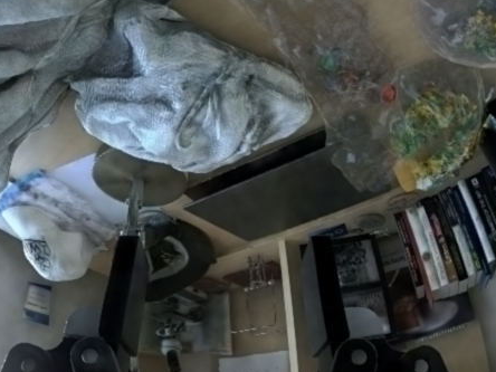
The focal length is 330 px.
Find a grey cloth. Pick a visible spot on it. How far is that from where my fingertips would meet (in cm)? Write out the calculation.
Where the fingertips would meet: pixel (223, 243), depth ≈ 11.9 cm
Grey cloth: pixel (202, 114), depth ≈ 36.8 cm
Forward = object depth − fingertip depth = 36.8 − 11.9 = 24.9 cm
Right of the fingertips ≈ -2.5 cm
Down from the fingertips ≈ -8.3 cm
Distance = √(forward² + right² + down²) = √(24.9² + (-2.5)² + (-8.3)²) = 26.4 cm
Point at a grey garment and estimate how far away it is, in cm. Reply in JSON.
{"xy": [5, 65], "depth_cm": 23.8}
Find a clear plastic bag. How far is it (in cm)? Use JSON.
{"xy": [293, 8], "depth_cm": 34.1}
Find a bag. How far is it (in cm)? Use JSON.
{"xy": [469, 8], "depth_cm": 29.3}
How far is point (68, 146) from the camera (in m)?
0.544
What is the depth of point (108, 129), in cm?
40.5
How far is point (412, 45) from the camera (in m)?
0.396
